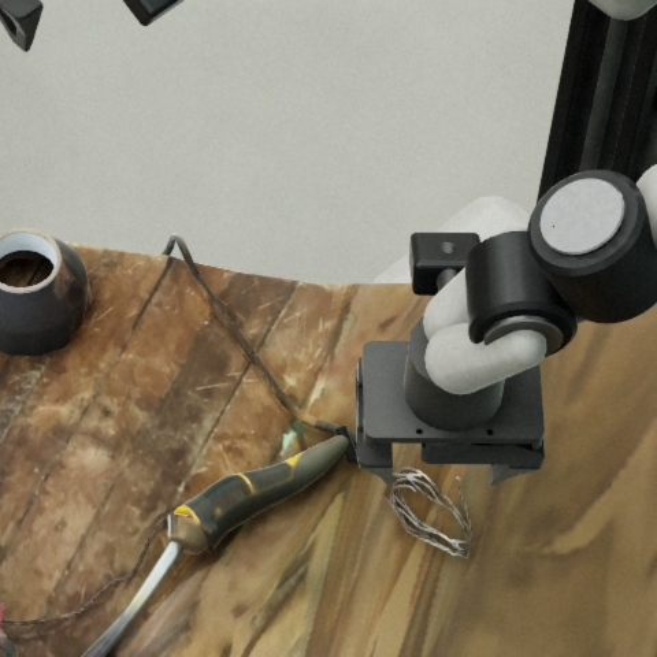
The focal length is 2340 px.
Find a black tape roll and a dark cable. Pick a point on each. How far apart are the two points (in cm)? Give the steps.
Black tape roll: at (22, 327), depth: about 152.7 cm
Dark cable: at (314, 420), depth: about 151.3 cm
Gap across the image: about 19.9 cm
Depth gap = 152.7 - 151.3 = 1.4 cm
Distance = sqrt(gap across the image^2 + depth gap^2) = sqrt(19.9^2 + 1.4^2) = 19.9 cm
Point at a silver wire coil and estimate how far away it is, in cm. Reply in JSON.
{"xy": [392, 496], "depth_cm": 148.3}
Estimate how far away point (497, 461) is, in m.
1.35
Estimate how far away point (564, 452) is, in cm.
150.6
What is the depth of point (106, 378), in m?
1.54
